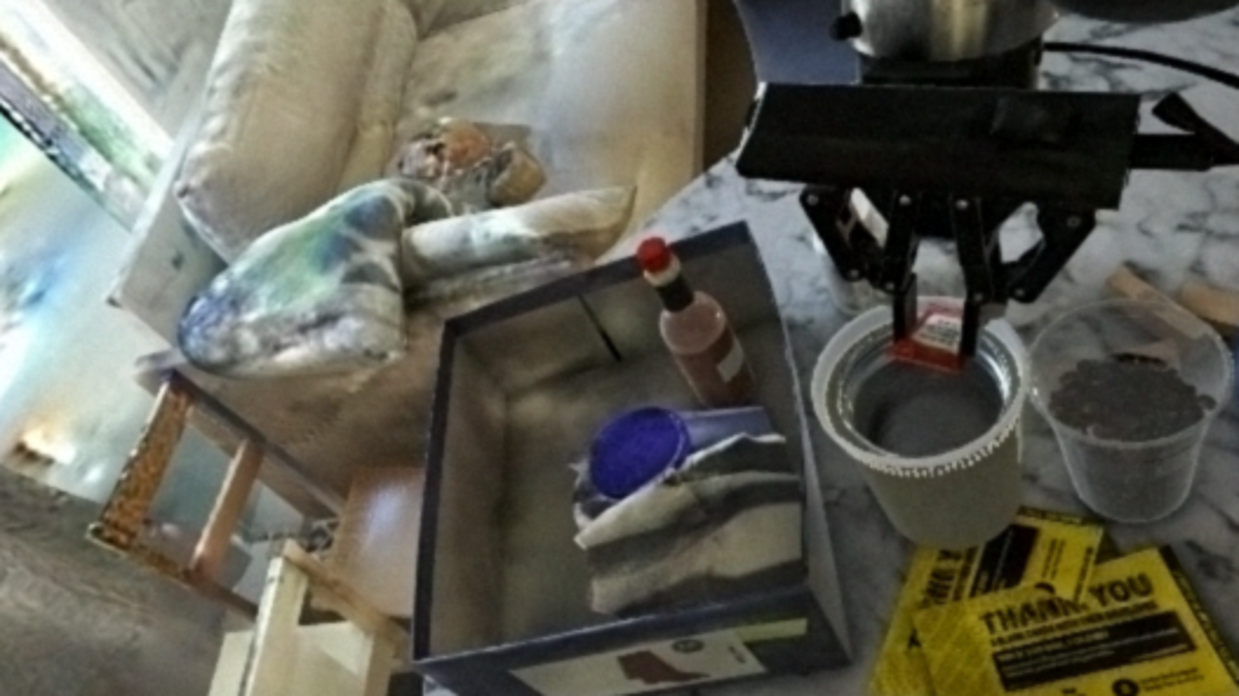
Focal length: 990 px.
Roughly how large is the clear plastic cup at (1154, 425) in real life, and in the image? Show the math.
True size ≈ 13.2 cm
Opposite edges: (1092, 301), (1188, 493)
Size in the image = √((1188 - 1092)² + (493 - 301)²) = 215 px
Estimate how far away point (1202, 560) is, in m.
0.585
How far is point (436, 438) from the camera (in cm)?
78.1
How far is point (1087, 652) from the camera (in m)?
0.573
